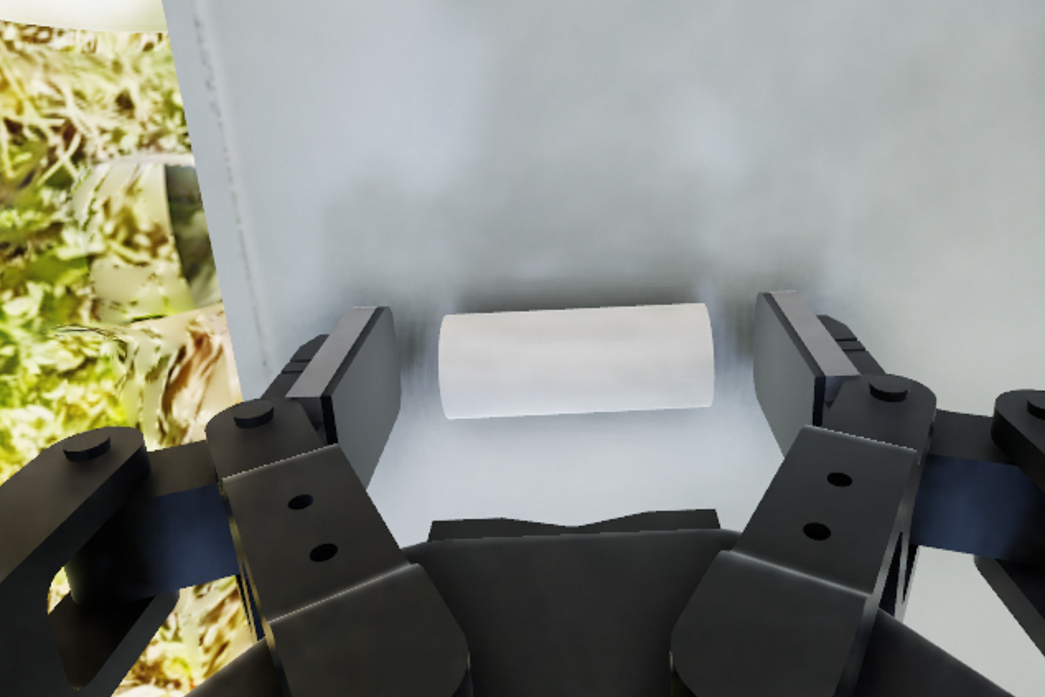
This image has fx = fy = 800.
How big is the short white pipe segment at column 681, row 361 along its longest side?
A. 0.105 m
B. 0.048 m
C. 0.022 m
B
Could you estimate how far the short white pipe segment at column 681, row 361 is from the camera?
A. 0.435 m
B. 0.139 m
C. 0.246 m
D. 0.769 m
B
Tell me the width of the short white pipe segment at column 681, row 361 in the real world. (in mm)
19 mm.
